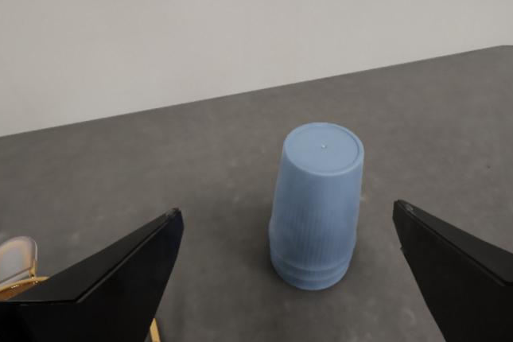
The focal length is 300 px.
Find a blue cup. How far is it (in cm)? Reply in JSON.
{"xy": [305, 229], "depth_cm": 22.9}
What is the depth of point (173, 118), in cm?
48.2
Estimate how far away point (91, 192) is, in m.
0.377
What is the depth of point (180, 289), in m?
0.292
